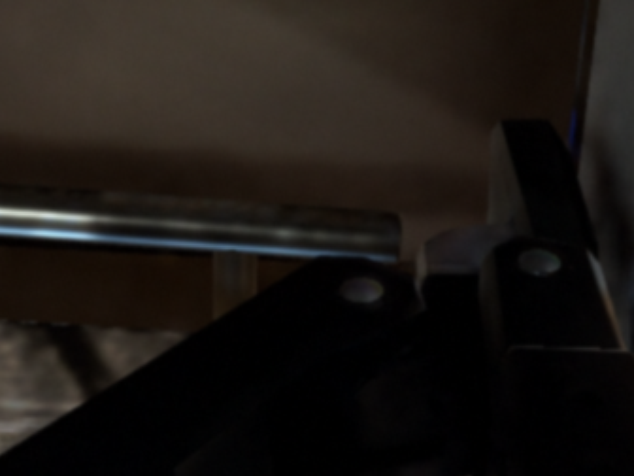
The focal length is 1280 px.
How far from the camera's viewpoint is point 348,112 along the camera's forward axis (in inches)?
17.62

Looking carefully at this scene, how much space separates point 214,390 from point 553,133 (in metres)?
0.072

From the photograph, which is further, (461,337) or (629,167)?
(629,167)

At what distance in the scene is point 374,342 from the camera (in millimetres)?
116

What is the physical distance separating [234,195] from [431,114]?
9.4 centimetres

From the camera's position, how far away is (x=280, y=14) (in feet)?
1.758

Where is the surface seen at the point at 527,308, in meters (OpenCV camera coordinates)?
(0.019, 0.007, 0.117)

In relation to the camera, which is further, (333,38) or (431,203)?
(333,38)

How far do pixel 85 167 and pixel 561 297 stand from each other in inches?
11.77

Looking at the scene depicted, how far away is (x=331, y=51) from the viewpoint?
19.65 inches

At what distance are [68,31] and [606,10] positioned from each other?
1.235 ft

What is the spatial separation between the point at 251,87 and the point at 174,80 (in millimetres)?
29

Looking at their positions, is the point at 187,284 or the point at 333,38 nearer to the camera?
the point at 187,284

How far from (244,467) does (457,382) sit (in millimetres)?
25

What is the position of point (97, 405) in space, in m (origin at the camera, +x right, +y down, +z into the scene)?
(-0.018, 0.014, 0.104)

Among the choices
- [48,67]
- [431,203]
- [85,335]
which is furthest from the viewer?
[48,67]

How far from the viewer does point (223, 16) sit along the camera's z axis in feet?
1.742

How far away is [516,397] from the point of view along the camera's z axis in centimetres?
9.9

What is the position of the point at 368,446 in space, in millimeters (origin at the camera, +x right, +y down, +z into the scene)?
(5, 20, 122)

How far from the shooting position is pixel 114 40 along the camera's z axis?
501 mm

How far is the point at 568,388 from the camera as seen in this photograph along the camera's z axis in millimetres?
99

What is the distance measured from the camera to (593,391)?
0.098 meters

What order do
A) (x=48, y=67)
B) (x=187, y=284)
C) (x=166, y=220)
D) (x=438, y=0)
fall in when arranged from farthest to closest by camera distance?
1. (x=438, y=0)
2. (x=48, y=67)
3. (x=187, y=284)
4. (x=166, y=220)
